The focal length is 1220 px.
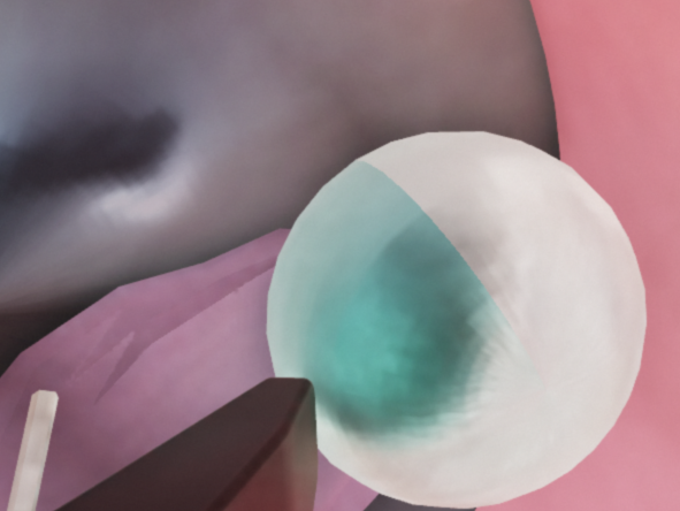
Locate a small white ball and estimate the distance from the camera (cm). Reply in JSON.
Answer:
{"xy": [429, 368], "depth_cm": 11.5}

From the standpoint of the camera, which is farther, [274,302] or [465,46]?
[465,46]

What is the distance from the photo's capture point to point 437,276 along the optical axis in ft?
0.377

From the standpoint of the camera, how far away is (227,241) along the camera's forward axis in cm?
15.1

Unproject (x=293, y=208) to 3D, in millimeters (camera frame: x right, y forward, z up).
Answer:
(-6, 153, 6)

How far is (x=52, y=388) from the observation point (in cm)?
13.9

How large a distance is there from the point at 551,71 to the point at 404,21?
0.89 inches

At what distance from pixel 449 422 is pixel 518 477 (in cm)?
1.2

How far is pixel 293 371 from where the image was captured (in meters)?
0.124

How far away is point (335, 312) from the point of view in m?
0.119

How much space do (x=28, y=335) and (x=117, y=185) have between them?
0.80 inches

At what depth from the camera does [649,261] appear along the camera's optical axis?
15.4 centimetres

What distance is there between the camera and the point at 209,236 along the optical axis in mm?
150

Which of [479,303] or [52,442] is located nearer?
[479,303]

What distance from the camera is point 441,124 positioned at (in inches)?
6.22

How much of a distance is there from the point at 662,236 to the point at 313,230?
0.051 m

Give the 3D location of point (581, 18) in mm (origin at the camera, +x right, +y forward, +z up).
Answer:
(30, 150, 29)

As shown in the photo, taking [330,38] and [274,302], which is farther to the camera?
[330,38]
